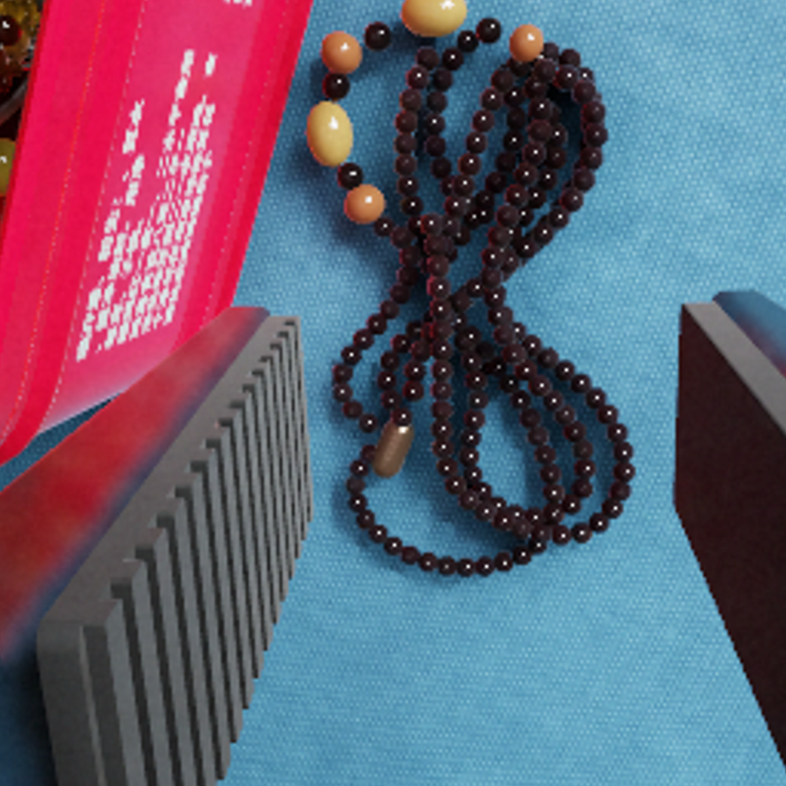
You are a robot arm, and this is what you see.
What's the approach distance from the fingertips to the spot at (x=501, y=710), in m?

0.056

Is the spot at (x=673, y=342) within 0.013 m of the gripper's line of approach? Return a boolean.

False

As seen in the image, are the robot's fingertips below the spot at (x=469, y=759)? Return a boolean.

False

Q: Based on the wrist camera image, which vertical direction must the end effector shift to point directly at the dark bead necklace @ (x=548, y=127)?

up

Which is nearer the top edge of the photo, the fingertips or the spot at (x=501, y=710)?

The fingertips

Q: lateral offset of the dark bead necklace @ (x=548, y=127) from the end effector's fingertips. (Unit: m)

right 0.008

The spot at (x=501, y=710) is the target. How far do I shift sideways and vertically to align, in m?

right 0.005, down 0.068

